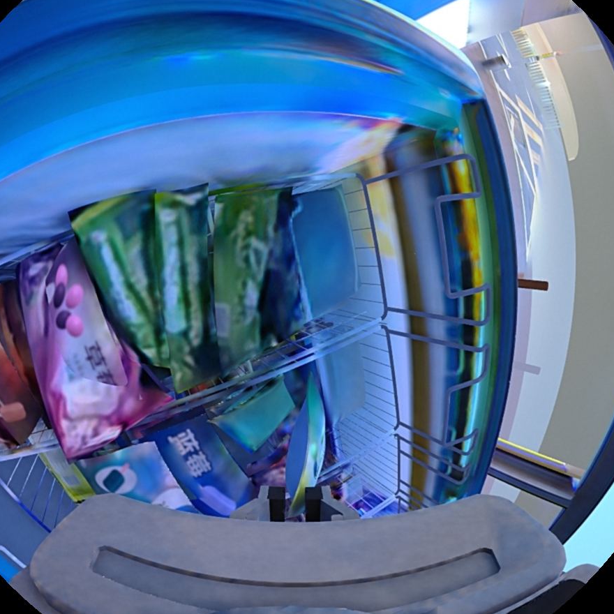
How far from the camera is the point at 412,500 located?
42.9 centimetres

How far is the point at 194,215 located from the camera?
0.215 meters

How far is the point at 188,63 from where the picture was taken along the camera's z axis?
0.280 feet

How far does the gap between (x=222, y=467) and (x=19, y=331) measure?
23.9 centimetres

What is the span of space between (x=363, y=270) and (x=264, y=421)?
0.750ft

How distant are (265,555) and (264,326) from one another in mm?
209

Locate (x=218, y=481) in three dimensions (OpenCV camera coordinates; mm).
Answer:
(-85, 171, 226)

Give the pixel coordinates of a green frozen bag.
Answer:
[252,291]

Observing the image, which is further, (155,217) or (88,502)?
(155,217)

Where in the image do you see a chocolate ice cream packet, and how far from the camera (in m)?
[15,409], 0.152 m

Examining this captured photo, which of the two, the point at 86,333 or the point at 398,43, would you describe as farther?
the point at 86,333

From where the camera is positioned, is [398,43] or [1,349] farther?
[1,349]

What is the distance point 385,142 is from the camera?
233 mm

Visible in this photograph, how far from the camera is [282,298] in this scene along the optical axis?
0.895 ft

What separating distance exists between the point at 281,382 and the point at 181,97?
0.841 ft

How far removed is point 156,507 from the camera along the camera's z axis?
0.092 m

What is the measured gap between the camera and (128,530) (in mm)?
70

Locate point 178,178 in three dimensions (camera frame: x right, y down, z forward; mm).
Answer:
(-110, -110, 206)

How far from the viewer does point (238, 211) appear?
23.5 cm

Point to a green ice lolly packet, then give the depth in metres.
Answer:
(179, 315), 0.222 metres
